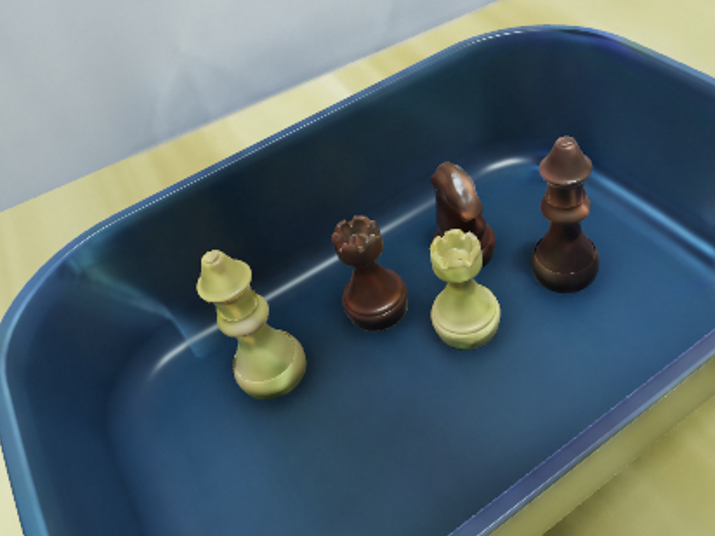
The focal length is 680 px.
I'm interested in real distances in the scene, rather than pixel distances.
I'd like to know the distance between point 195,444 and point 601,290.
Around 15.6 cm
So how far away from us is point 528,141 in this picture?
Around 30.2 cm
Estimate the distance from the camera to point 195,444.
Around 24.3 cm
